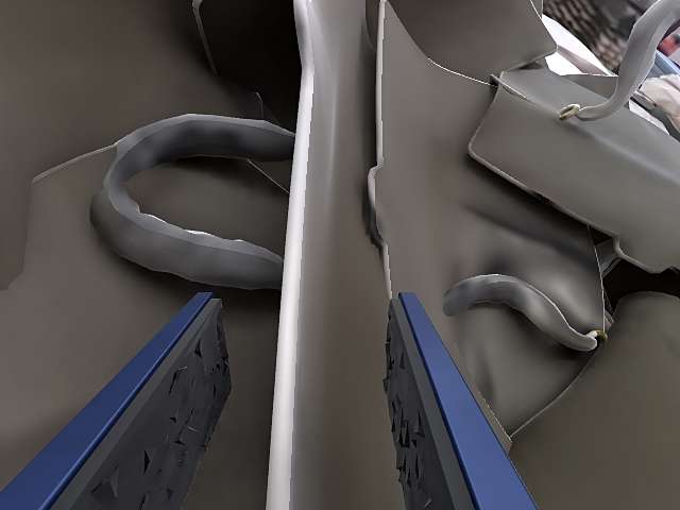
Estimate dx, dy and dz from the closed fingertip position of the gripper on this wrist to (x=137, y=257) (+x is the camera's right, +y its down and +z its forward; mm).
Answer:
(-63, -21, 39)

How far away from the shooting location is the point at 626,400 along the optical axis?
0.622 feet

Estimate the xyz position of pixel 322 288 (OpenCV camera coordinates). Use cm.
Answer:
(-0.6, 1.2, 13.2)

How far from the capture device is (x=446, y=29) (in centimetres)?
31.1

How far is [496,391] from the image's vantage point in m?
0.214

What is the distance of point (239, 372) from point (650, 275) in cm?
38.4

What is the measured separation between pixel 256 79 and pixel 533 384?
258 mm

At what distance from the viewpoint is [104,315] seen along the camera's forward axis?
12.8 centimetres

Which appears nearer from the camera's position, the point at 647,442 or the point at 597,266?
the point at 647,442

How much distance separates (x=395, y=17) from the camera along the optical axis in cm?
24.3

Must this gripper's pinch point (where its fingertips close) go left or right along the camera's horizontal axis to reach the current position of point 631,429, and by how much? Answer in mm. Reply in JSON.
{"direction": "right", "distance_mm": 148}

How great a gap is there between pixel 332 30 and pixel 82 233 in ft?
0.444

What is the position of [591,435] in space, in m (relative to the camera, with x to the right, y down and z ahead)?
(0.120, 0.086, 0.173)

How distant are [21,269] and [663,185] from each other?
1.220 ft

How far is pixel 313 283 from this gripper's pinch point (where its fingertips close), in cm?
3.5

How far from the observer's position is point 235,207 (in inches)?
6.50

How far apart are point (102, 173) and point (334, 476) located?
0.134m

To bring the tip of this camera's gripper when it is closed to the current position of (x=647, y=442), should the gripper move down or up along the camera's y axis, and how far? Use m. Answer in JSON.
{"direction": "down", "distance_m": 0.066}

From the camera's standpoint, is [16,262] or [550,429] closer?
[16,262]

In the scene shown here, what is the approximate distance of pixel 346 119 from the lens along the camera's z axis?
0.202 m

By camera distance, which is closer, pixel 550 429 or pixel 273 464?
pixel 273 464

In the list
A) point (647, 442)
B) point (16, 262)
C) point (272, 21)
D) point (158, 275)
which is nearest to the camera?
point (16, 262)

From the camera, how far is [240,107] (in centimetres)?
21.7

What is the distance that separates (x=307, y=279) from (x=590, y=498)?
15.2 cm

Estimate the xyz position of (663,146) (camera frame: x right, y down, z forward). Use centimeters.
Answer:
(28.0, -9.4, 31.3)

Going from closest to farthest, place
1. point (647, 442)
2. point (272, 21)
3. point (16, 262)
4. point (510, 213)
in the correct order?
point (16, 262), point (647, 442), point (272, 21), point (510, 213)

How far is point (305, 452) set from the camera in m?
0.096
